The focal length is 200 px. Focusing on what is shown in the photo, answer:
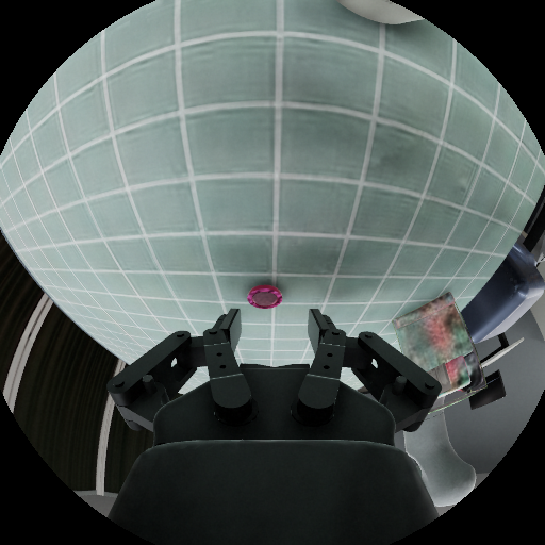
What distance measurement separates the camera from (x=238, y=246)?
13.8 cm

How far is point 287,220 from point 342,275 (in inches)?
2.64

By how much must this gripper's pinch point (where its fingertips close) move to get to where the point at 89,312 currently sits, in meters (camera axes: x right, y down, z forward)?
(-0.292, 0.026, 0.078)

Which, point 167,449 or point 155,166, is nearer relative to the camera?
point 167,449

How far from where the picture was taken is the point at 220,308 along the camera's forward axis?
194 millimetres

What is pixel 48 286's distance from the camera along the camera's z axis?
188 millimetres

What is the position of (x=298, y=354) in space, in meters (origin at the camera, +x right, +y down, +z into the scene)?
(0.039, 0.122, 0.284)

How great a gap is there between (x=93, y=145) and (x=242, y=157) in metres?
0.100

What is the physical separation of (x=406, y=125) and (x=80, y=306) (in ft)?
1.385

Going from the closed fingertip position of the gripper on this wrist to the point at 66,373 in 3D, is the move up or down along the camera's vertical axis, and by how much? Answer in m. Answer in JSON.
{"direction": "down", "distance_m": 0.381}

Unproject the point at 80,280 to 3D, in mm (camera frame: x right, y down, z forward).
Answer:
(-234, 10, 170)

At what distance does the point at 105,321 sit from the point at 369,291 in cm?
37.0

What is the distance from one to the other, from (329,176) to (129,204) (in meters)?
0.129

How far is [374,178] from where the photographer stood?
0.098 m

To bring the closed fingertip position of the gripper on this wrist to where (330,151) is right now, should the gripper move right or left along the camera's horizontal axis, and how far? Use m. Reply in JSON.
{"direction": "right", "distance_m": 0.028}

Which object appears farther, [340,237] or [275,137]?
[340,237]

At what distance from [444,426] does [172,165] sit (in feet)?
2.057

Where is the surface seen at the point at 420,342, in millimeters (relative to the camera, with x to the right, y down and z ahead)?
(161, 76, 171)

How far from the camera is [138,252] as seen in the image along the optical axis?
14.1 centimetres

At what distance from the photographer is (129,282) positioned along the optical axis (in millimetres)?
169

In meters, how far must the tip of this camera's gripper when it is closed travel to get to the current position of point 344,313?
0.088

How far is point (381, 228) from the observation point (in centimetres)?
12.3

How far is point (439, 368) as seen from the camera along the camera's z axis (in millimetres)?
142

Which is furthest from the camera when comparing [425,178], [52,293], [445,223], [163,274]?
[52,293]

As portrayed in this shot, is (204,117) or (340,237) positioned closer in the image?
(204,117)

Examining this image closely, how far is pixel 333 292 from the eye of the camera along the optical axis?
173mm

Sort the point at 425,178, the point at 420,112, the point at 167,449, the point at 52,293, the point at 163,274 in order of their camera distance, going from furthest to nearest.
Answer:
the point at 52,293 > the point at 163,274 > the point at 425,178 > the point at 420,112 > the point at 167,449
